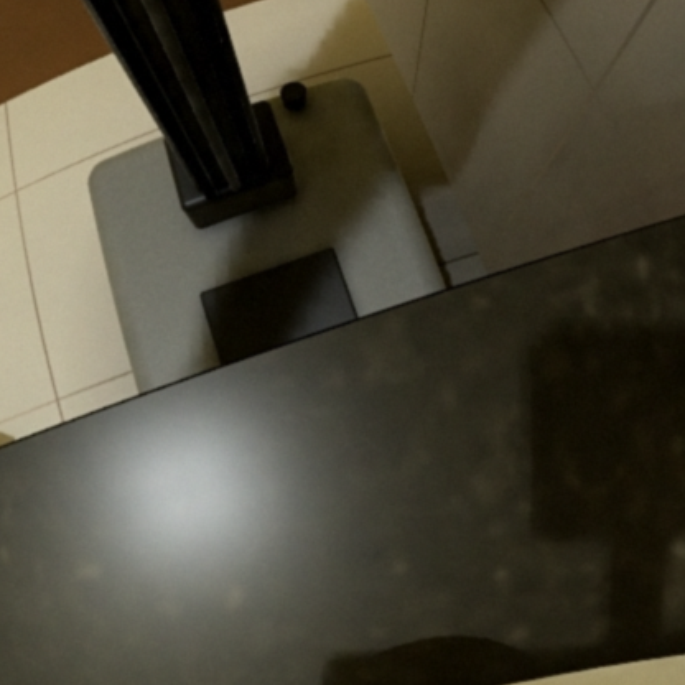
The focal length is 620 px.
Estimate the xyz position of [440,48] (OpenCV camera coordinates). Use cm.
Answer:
(14.6, -45.0, 86.0)

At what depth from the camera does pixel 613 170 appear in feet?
1.73

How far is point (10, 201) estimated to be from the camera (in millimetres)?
1109

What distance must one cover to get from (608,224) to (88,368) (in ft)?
2.89

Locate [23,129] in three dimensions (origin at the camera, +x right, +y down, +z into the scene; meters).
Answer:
(-0.674, -0.460, 1.137)

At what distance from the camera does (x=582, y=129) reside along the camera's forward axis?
555 millimetres

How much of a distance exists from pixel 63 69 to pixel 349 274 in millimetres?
827

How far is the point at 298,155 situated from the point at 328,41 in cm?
42.0

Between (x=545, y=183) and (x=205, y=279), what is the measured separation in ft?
1.56

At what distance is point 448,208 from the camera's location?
1.08 meters

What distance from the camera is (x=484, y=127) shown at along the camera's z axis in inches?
32.03

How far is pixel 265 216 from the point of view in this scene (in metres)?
0.87

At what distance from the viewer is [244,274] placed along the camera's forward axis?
0.86m

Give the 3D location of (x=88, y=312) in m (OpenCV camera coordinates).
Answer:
(-0.466, -0.060, 1.064)

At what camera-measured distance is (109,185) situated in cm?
88.7

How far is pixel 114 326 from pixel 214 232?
322 millimetres

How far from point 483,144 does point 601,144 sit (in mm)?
333

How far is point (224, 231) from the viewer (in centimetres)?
86.8
